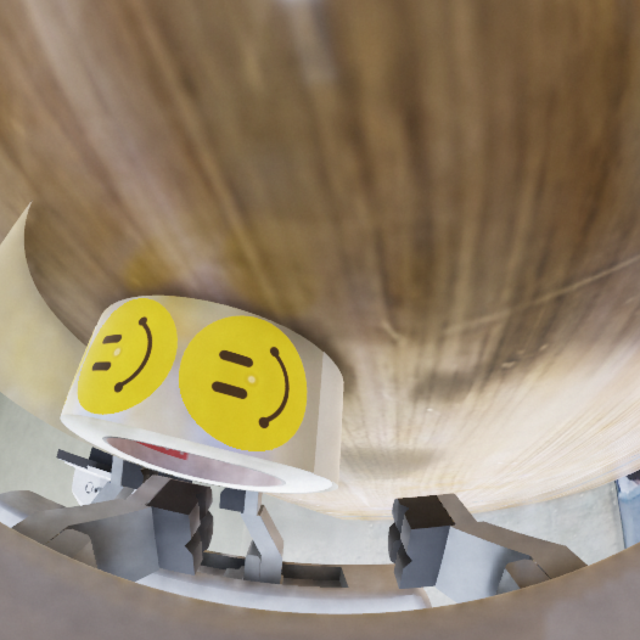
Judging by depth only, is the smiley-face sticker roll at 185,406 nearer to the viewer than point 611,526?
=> Yes.
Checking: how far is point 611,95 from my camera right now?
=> ~0.03 m.
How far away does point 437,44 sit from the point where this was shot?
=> ~0.03 m.
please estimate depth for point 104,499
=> ~0.12 m.
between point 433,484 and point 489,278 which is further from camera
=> Point 433,484.
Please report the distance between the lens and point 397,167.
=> ~0.04 m.
